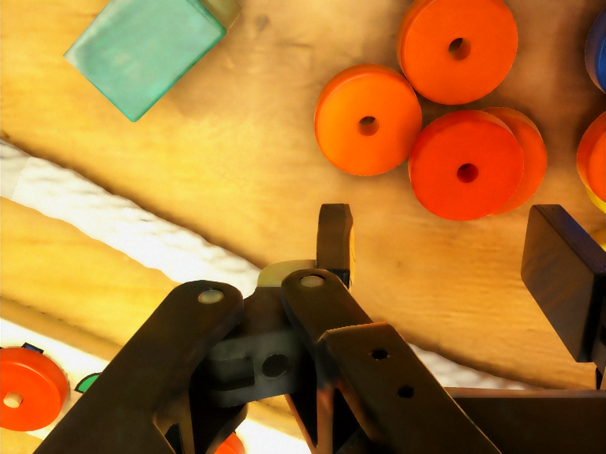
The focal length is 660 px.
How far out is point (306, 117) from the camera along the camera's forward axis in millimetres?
229

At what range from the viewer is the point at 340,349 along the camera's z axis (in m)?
0.097

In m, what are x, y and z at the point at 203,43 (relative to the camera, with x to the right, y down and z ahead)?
(-0.028, -0.051, 0.181)

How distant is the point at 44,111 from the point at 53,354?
0.097 m

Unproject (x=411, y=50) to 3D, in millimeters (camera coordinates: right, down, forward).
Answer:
(34, -56, 207)

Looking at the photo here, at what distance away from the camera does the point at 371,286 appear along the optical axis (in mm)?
259

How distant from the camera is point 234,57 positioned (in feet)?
0.722

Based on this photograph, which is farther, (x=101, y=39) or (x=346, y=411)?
(x=101, y=39)

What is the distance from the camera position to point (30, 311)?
266 mm

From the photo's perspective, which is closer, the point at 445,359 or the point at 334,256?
the point at 334,256

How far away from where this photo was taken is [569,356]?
0.894ft

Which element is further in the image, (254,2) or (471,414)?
(254,2)

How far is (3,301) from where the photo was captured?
26.3 cm

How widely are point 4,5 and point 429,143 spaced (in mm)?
146

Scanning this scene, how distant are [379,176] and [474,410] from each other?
0.152 m

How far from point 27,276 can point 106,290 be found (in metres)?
0.031

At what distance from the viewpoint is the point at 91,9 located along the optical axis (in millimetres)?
214
